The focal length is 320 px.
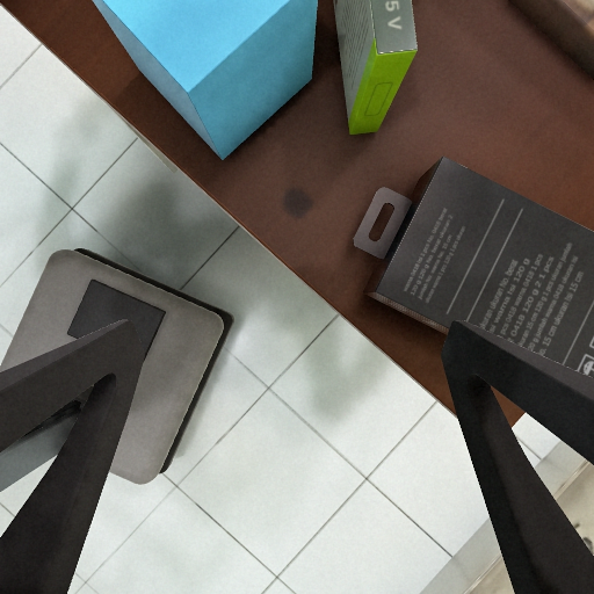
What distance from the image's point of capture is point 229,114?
0.612ft

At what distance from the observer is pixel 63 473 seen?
70 millimetres

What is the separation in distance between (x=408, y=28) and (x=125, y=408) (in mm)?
197

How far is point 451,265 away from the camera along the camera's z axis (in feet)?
0.618

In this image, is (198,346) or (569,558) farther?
(198,346)

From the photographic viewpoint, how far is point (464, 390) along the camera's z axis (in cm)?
8.2

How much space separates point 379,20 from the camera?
150mm

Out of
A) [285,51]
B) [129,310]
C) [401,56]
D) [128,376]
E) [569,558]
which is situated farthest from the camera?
[129,310]

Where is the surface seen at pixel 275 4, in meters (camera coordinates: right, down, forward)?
(-0.010, -0.138, 0.150)

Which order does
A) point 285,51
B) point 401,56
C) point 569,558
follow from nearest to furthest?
point 569,558 < point 401,56 < point 285,51

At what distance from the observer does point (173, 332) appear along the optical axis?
30.94 inches

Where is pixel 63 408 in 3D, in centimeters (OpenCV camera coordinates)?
(-47.7, 22.8, 64.9)

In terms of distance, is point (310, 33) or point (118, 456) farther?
point (118, 456)

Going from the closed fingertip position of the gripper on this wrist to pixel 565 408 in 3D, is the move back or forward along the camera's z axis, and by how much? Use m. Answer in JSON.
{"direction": "back", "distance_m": 0.040}

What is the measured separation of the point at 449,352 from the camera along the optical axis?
0.090 meters

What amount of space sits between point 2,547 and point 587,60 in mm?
368

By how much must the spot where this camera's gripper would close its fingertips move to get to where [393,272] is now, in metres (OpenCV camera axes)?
(0.058, -0.026, 0.095)

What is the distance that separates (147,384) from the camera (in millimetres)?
785

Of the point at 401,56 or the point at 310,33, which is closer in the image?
the point at 401,56

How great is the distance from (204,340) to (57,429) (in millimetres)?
332

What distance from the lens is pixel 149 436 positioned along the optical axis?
784mm

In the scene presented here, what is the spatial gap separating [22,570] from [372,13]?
0.225 meters

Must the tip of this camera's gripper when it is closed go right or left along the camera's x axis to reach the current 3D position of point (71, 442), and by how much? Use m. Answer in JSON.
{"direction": "left", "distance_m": 0.051}

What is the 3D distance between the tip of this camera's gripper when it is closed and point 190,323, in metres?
0.743

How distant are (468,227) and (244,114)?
0.501 feet

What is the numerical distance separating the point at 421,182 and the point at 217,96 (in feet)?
0.439

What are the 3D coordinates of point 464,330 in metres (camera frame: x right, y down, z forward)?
(0.043, 0.009, 0.082)
